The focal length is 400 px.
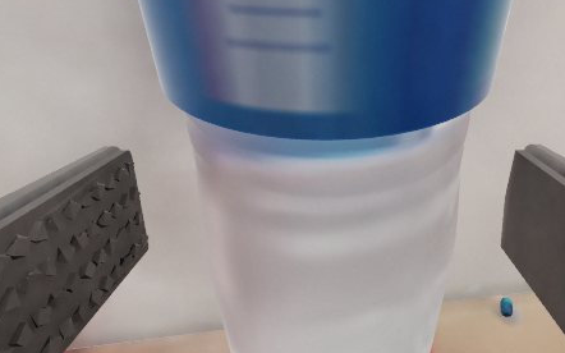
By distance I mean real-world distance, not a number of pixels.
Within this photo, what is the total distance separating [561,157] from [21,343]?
0.094m

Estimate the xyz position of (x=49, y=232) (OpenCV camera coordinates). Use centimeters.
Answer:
(-3.5, 0.8, 6.9)

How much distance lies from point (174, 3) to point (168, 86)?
16 millimetres

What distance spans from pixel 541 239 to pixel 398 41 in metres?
0.051

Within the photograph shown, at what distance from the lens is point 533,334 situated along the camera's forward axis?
0.146m

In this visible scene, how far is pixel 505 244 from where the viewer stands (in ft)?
0.284

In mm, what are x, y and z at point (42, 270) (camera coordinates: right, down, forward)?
(-35, 14, 67)

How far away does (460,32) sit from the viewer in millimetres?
49

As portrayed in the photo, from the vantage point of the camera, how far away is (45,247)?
6.8 cm

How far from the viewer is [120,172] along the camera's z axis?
0.290 feet

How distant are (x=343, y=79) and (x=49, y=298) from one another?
0.186 feet

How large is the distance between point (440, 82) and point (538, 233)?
41 millimetres

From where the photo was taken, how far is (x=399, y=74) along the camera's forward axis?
4.9 cm

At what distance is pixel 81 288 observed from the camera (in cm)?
7.7

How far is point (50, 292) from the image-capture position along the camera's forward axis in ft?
0.229

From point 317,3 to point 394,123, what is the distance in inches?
0.73

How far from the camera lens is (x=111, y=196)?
0.087 meters

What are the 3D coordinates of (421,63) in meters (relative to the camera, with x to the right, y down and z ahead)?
(0.018, -0.014, 0.049)
